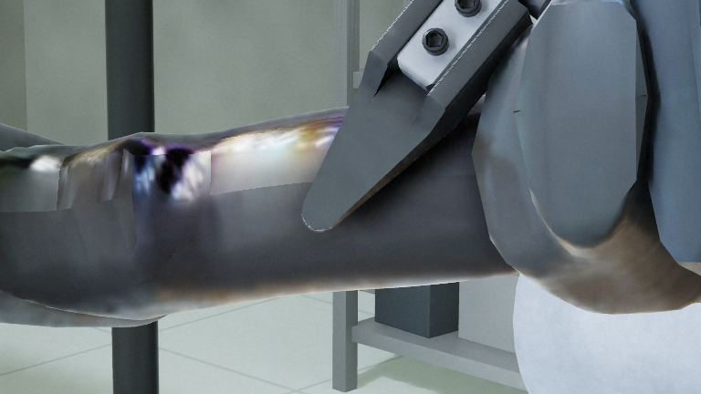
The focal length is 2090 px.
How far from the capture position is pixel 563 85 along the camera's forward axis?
0.380m

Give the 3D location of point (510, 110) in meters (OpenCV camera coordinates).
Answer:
(0.031, -0.017, 0.410)

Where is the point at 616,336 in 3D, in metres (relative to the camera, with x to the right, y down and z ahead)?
(0.127, 0.067, 1.001)

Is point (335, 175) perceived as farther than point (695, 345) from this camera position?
No

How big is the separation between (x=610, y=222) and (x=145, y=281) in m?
0.105

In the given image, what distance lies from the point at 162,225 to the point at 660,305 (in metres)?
0.106

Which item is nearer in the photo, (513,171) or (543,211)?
(543,211)

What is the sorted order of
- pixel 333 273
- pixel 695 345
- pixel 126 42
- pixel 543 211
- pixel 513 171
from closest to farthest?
1. pixel 543 211
2. pixel 513 171
3. pixel 333 273
4. pixel 695 345
5. pixel 126 42

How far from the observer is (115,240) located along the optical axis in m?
0.427

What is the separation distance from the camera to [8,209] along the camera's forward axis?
43.1cm

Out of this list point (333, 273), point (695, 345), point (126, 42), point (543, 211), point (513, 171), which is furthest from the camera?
point (126, 42)

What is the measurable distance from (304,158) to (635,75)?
0.084 meters

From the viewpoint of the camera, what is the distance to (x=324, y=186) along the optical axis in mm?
422

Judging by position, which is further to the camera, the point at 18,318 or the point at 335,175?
the point at 18,318

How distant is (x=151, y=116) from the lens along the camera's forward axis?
191.7 centimetres

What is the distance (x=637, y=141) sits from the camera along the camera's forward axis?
1.233 ft

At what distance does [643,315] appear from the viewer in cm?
99.1

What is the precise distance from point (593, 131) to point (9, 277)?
13.2 centimetres

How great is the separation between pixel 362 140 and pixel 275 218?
27 mm

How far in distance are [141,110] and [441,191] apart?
4.901 ft

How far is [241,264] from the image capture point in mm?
438

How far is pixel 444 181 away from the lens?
1.405ft

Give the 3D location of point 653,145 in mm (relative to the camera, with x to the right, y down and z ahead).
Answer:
(55, -9, 379)
